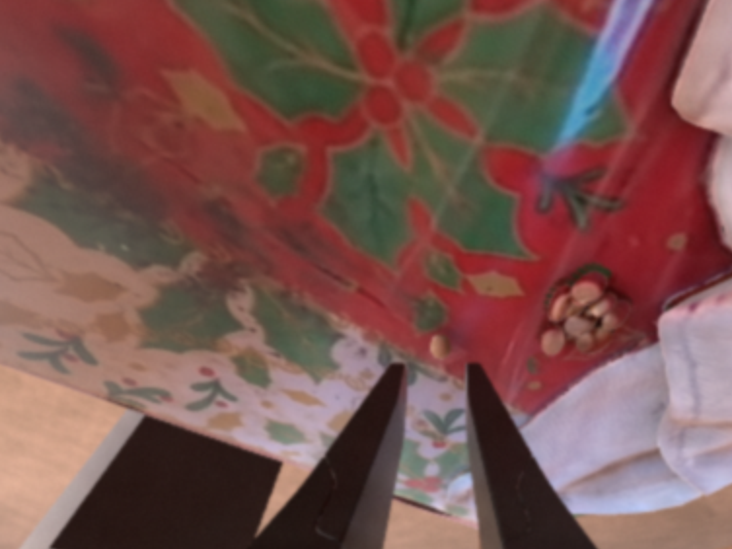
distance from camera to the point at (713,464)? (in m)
0.11 metres from the camera.
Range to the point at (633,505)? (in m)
Maybe 0.14 metres.
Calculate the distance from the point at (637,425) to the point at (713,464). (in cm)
Looks like 3 centimetres.
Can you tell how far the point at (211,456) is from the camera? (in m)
Roughly 0.41 metres.
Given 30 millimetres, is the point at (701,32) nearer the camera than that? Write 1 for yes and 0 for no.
0
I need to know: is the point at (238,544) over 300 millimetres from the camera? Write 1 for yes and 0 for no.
1
